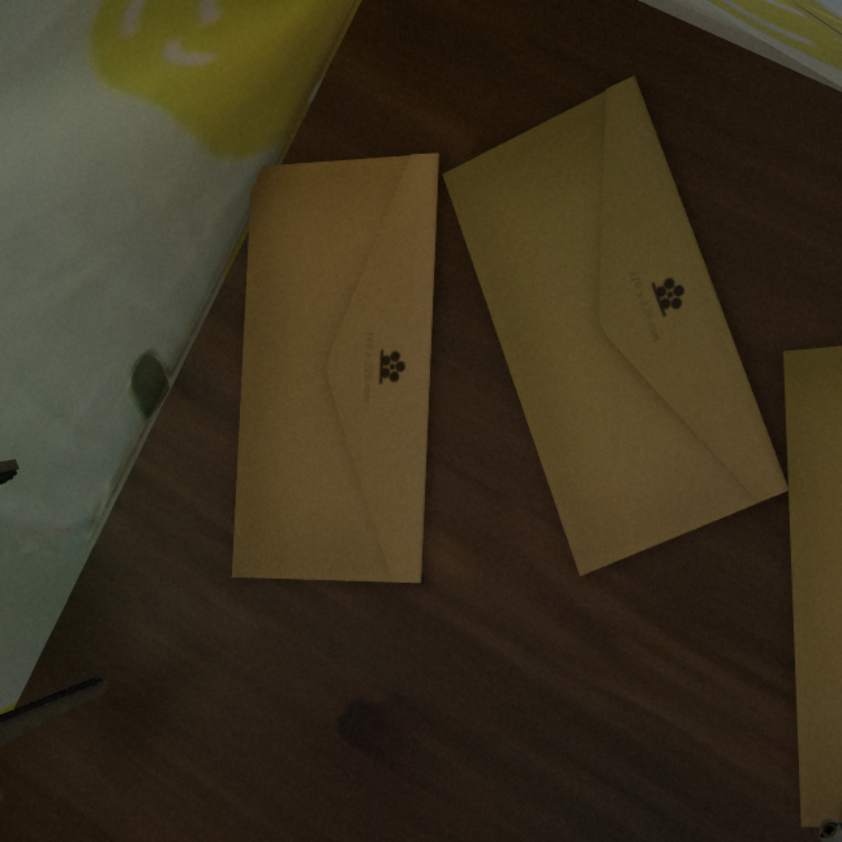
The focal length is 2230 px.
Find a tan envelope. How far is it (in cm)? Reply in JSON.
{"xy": [666, 394], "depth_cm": 102.2}
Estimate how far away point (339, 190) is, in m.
1.12
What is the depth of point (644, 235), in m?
1.04
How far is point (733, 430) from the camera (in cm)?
100.6
